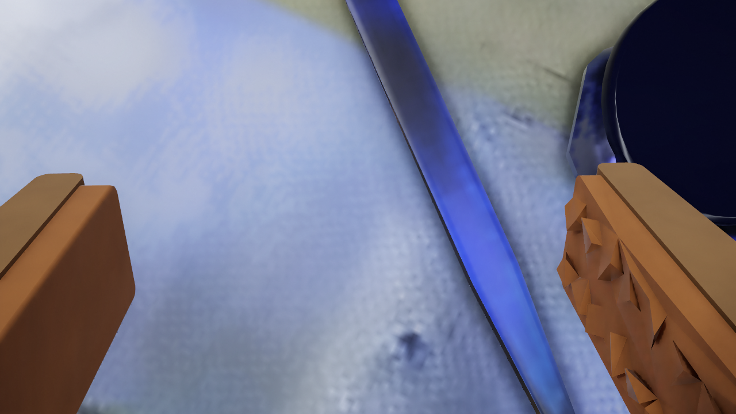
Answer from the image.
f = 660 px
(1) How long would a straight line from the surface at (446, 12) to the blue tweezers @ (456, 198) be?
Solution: 40 millimetres
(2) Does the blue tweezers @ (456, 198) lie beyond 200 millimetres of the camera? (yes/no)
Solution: no
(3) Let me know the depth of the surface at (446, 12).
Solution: 137 millimetres
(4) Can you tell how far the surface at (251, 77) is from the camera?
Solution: 134 millimetres
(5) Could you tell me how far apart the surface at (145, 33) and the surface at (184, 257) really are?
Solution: 46 millimetres
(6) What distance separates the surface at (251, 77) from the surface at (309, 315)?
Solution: 49 millimetres
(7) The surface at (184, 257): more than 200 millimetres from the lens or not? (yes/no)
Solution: no
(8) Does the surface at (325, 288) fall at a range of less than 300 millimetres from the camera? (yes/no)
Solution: yes
